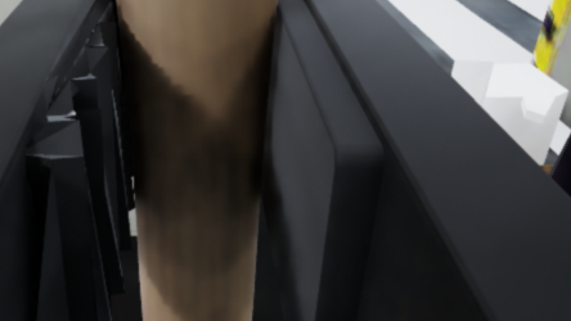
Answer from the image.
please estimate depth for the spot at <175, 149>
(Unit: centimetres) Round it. 6 cm.
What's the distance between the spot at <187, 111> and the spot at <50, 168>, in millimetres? 26 mm.
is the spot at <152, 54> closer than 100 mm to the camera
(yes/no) Yes.
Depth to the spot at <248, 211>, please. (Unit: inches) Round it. 3 in.
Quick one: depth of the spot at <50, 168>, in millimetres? 35 mm.
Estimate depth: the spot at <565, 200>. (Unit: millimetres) 34 mm.
